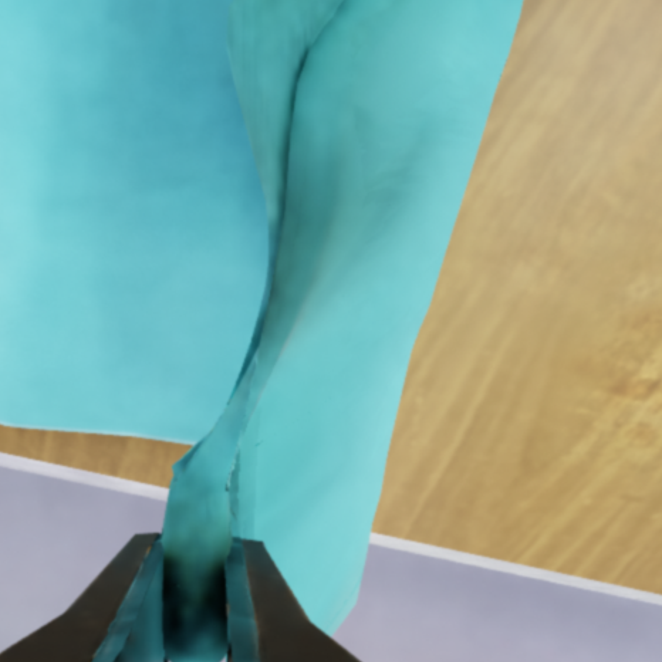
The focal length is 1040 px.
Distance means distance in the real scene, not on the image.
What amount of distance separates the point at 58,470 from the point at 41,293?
105 millimetres

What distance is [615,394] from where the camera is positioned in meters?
0.27

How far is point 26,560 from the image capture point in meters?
0.33

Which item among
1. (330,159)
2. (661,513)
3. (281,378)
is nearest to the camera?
(330,159)

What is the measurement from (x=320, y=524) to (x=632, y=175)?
101mm

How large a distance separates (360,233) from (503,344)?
0.14 m

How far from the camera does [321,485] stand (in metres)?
0.17

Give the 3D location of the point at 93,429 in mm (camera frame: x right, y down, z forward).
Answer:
(-63, 26, 270)

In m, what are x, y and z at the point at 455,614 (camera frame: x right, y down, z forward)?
(0.045, 0.103, 0.374)

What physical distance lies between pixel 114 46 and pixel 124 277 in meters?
0.06

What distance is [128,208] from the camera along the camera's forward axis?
0.712ft

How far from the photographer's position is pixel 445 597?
1.238ft

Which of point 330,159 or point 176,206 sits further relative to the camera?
point 176,206

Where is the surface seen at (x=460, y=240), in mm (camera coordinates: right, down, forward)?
(29, -20, 236)

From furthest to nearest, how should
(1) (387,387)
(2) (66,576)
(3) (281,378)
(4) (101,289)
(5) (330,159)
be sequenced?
(2) (66,576) > (4) (101,289) > (1) (387,387) > (3) (281,378) > (5) (330,159)

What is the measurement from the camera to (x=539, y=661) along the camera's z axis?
14.63 inches

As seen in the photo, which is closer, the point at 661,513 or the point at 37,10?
the point at 37,10

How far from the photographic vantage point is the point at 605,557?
0.32 meters

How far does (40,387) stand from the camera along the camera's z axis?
258 millimetres

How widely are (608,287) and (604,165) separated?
3.4cm

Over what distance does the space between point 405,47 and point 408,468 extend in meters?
0.20

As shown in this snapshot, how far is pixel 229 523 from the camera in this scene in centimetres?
13.7

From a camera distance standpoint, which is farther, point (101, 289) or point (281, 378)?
point (101, 289)
